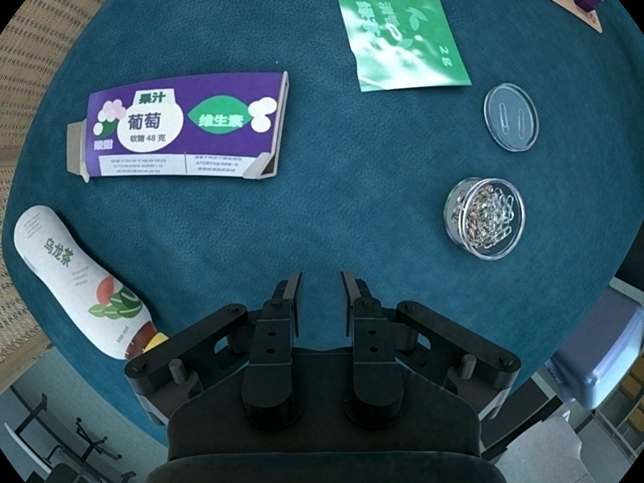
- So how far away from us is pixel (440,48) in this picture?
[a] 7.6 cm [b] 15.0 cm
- [b] 15.0 cm
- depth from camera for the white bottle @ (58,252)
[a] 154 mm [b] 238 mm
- [a] 154 mm
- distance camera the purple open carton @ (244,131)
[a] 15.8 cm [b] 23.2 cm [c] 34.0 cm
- [a] 15.8 cm
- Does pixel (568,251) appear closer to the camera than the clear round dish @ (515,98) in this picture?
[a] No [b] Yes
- [a] No
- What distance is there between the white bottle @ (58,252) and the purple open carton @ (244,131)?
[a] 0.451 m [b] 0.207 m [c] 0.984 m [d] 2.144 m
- [b] 0.207 m
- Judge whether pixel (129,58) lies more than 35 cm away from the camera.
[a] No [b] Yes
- [a] No
